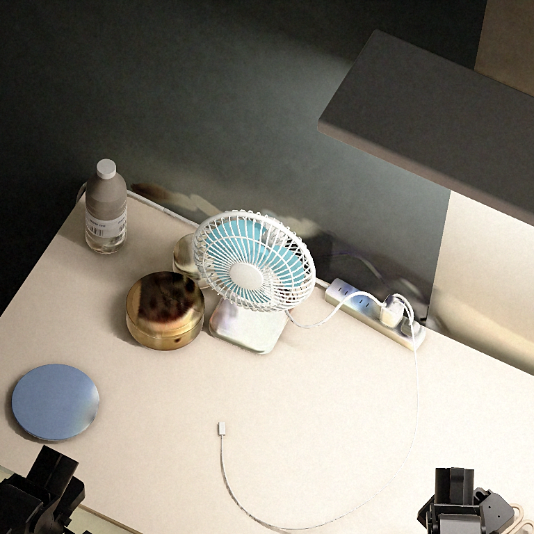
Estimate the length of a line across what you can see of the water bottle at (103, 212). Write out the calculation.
True size ≈ 6.4 cm
Edge pixels: (85, 212), (126, 212)
Size in pixels = 126 − 85 = 41 px
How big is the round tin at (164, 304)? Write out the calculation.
True size ≈ 12.4 cm
Edge pixels: (126, 304), (205, 304)
Size in pixels = 205 − 126 = 79 px
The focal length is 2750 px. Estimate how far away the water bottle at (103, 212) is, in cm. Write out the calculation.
Distance = focal length × true size / size in pixels = 2750 × 6.4 / 41 = 429.3 cm
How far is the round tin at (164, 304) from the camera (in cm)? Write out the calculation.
Distance = focal length × true size / size in pixels = 2750 × 12.4 / 79 = 431.6 cm
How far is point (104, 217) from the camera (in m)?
4.342
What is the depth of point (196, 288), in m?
4.358
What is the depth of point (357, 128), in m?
3.771
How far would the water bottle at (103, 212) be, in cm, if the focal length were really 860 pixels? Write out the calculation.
Distance = focal length × true size / size in pixels = 860 × 6.4 / 41 = 134.2 cm
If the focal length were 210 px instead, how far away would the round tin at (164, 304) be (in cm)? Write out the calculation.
Distance = focal length × true size / size in pixels = 210 × 12.4 / 79 = 33.0 cm
